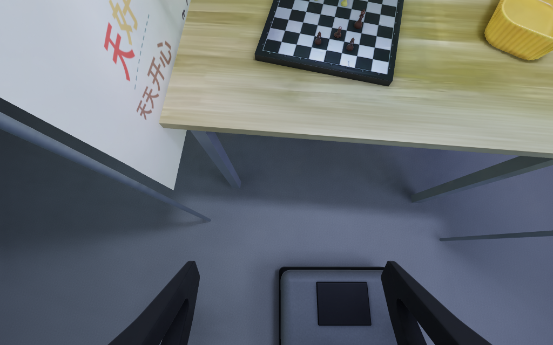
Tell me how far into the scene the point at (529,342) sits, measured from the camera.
It's 103.6 cm away.
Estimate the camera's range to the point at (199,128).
Roughly 52.9 cm.
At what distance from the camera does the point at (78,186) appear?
123.0 cm.
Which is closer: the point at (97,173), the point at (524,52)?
The point at (524,52) sits closer.
